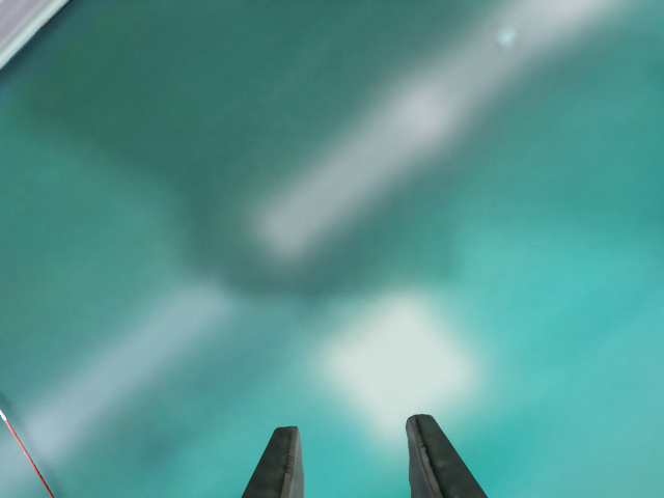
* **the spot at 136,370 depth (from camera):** 198mm
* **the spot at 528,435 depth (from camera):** 195mm
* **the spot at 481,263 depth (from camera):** 184mm
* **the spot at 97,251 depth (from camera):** 190mm
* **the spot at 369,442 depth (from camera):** 199mm
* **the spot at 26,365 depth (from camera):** 200mm
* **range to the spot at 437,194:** 181mm
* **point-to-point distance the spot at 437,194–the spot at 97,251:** 137mm
